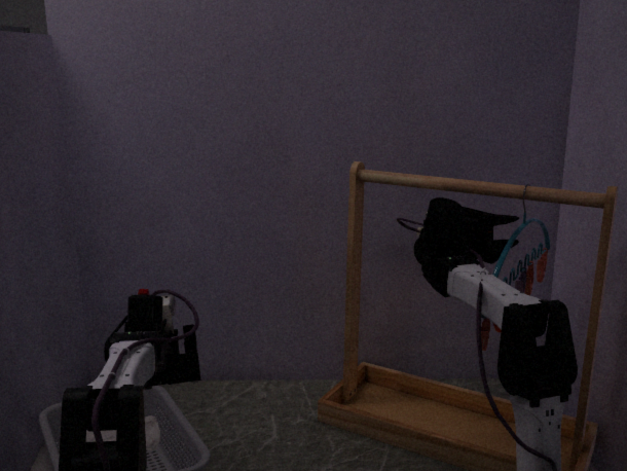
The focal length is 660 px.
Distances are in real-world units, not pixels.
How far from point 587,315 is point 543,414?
2.092ft

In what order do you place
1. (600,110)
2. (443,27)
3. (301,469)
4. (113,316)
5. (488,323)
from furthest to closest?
(113,316)
(443,27)
(600,110)
(301,469)
(488,323)

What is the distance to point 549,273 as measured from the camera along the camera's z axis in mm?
1689

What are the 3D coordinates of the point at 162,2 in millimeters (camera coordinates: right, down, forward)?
(-342, -528, 1495)

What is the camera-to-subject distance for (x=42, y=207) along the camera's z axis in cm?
140.5

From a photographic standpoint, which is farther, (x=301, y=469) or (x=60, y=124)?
(x=60, y=124)

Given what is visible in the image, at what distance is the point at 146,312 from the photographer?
1.050 m

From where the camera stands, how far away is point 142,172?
1581mm

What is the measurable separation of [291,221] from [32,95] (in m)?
0.648

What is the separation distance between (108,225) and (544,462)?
1117 mm

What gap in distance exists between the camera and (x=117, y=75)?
1527 millimetres

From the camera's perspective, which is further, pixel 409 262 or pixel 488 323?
pixel 409 262

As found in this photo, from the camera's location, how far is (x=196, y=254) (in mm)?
1634

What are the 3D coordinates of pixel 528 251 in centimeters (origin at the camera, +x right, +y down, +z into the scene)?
(54.0, 4.0, 167.3)

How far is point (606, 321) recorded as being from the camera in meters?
1.417

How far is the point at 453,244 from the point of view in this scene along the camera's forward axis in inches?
46.13

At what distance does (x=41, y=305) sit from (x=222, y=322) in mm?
461
